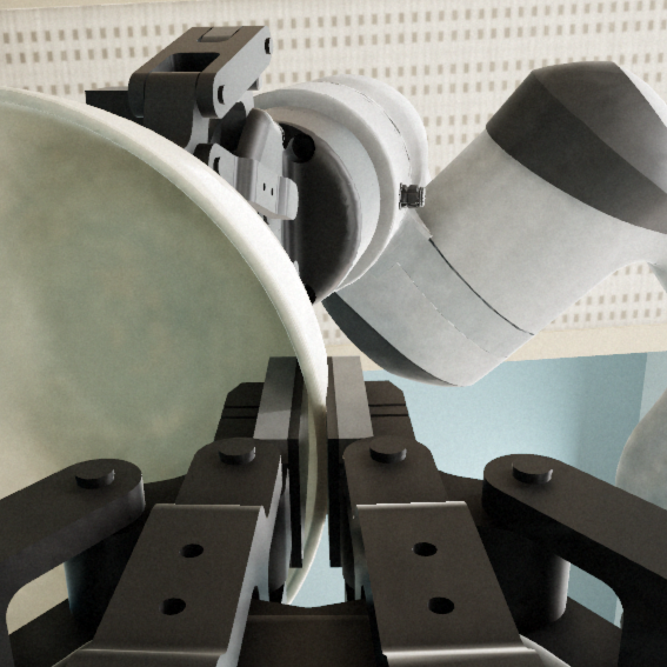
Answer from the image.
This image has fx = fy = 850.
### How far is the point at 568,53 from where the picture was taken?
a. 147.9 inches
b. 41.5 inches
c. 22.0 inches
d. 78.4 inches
b

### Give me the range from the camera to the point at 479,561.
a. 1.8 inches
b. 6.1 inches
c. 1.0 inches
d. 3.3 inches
d

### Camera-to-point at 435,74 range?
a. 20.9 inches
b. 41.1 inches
b

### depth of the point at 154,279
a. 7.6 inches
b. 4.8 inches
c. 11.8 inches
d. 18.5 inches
a

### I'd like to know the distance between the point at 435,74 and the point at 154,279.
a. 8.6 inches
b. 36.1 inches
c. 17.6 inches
b

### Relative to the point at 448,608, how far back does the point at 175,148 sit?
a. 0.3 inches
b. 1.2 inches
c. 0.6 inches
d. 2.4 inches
d

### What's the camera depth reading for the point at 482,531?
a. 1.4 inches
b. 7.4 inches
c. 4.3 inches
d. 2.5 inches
c

